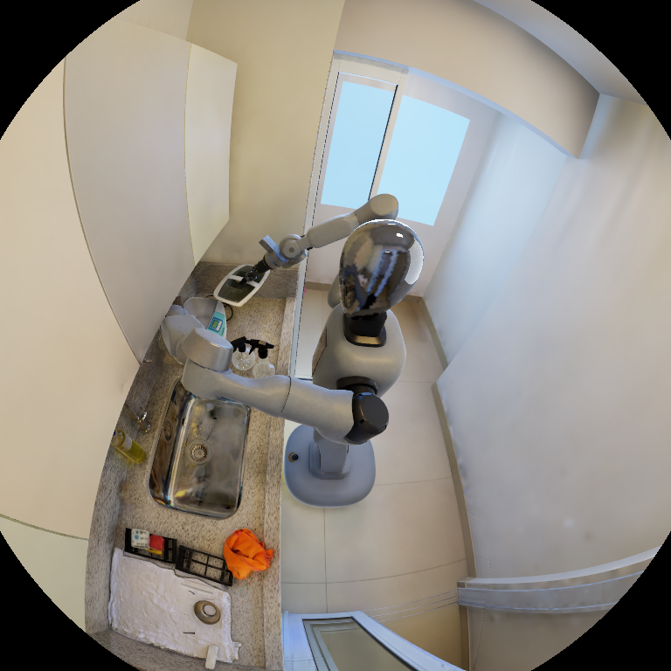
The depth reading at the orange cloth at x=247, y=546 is 55.6 cm.
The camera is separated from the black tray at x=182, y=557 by 51.2 cm.
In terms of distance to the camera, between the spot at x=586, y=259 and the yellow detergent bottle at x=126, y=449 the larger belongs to the spot at x=586, y=259.
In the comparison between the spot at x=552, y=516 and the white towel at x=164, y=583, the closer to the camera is the white towel at x=164, y=583.
